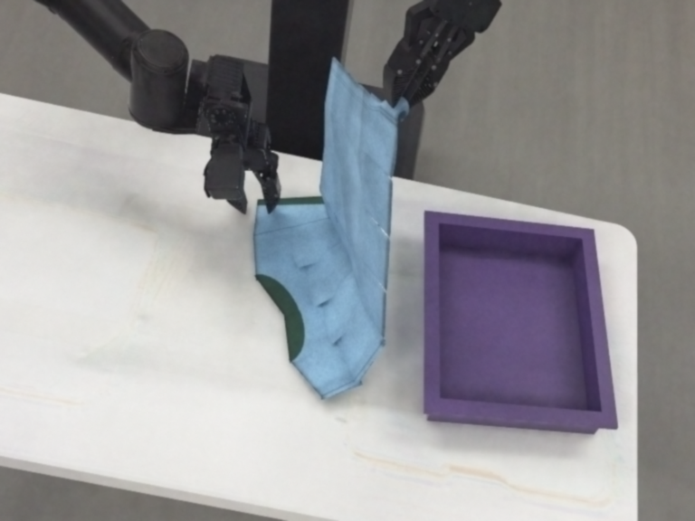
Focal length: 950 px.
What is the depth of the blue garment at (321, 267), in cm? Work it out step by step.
True size ≈ 45.3 cm
Edge pixels: (310, 384), (341, 65)
Size in pixels = √((341 - 310)² + (384 - 65)²) = 321 px
Depth = focal length · true size / size in pixels = 950 · 45.3 / 321 = 134.1 cm
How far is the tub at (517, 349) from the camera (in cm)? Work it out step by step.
True size ≈ 27.7 cm
Edge pixels: (423, 322), (605, 322)
Size in pixels = 605 - 423 = 182 px
Depth = focal length · true size / size in pixels = 950 · 27.7 / 182 = 144.6 cm
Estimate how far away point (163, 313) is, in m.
1.381
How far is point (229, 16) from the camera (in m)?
2.824
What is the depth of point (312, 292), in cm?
142.5
